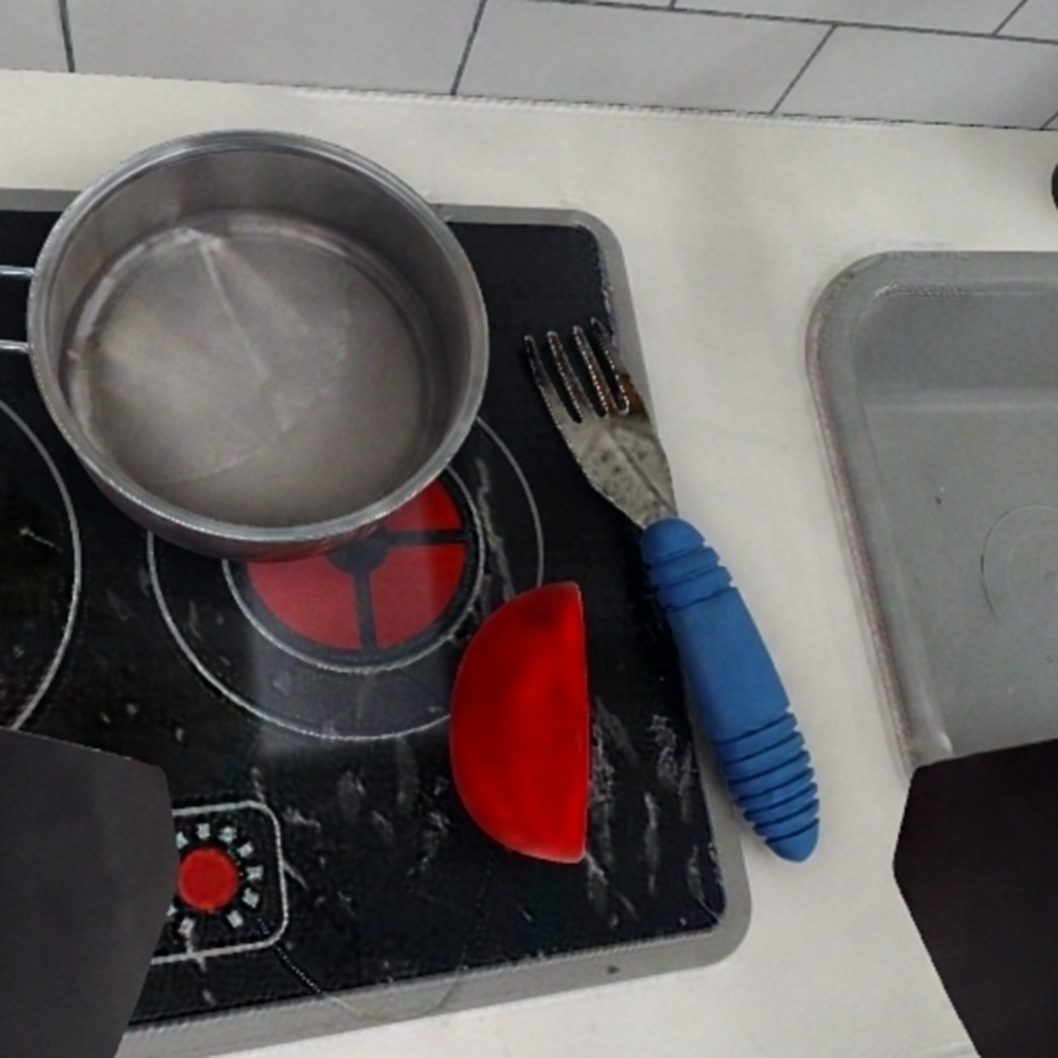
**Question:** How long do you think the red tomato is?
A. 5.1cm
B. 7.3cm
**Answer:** A. 5.1cm

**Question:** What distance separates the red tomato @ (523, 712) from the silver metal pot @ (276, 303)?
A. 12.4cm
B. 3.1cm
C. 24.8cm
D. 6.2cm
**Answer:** A. 12.4cm

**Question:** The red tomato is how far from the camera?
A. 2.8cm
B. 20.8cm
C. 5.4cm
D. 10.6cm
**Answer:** B. 20.8cm

